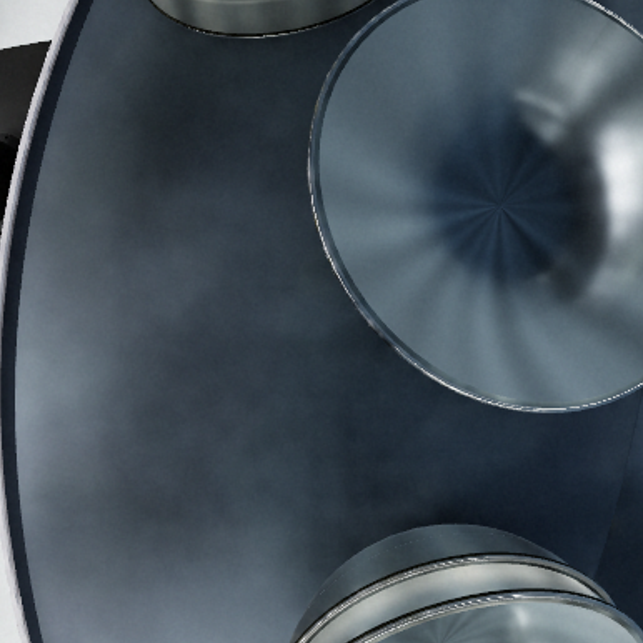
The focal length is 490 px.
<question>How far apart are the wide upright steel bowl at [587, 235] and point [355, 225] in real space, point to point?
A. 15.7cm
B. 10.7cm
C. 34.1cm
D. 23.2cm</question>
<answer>B</answer>
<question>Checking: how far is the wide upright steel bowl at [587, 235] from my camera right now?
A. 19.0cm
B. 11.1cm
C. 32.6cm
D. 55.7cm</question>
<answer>A</answer>
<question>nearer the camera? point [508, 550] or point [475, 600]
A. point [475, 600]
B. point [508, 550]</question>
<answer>A</answer>
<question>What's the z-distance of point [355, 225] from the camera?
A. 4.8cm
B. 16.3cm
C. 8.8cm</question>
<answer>B</answer>
